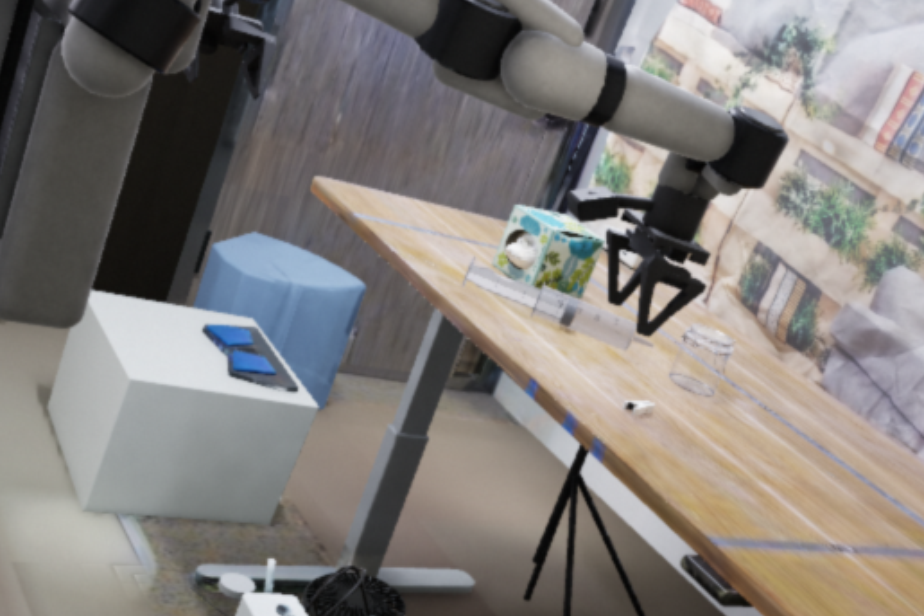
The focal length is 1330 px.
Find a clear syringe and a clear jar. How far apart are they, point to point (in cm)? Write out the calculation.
Clear syringe: at (600, 329), depth ≈ 207.7 cm
Clear jar: at (700, 367), depth ≈ 201.8 cm
Gap across the image ≈ 16.2 cm
Depth gap = 207.7 - 201.8 = 5.9 cm
Distance = sqrt(gap across the image^2 + depth gap^2) = sqrt(16.2^2 + 5.9^2) = 17.2 cm
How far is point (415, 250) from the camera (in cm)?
219.9
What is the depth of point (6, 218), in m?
1.281
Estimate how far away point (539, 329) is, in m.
2.035
